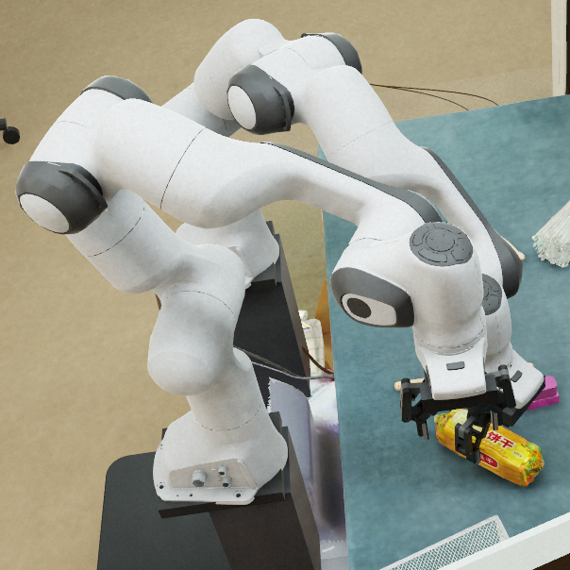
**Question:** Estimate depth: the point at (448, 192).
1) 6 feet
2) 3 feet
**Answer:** 1

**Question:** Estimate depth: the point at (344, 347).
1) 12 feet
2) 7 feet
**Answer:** 2

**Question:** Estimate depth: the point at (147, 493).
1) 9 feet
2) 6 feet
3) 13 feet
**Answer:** 1

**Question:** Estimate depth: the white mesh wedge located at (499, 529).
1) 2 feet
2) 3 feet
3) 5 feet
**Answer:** 3

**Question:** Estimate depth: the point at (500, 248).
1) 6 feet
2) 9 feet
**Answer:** 1

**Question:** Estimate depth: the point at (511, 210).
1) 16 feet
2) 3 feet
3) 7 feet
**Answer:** 3

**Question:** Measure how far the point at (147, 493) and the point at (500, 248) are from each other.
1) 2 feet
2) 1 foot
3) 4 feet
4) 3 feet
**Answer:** 3

